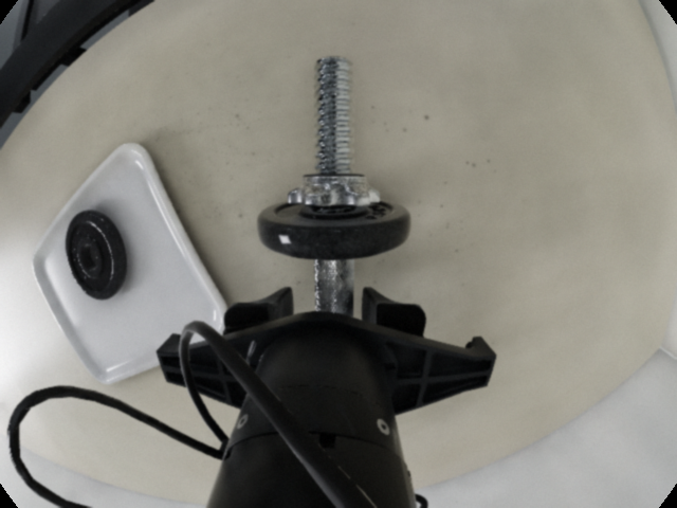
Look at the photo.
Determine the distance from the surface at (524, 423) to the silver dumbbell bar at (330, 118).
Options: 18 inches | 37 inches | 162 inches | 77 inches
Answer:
18 inches
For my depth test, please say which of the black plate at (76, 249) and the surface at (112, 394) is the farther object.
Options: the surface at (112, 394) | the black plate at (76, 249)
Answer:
the surface at (112, 394)
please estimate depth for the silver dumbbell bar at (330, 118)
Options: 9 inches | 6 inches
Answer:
6 inches
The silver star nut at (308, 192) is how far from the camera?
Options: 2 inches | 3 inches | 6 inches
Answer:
6 inches
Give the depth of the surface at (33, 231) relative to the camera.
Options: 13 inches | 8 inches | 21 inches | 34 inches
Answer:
8 inches
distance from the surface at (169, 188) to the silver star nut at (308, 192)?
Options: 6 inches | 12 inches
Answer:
6 inches
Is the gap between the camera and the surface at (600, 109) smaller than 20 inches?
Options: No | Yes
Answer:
Yes
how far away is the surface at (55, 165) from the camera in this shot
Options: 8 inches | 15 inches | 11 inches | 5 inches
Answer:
8 inches
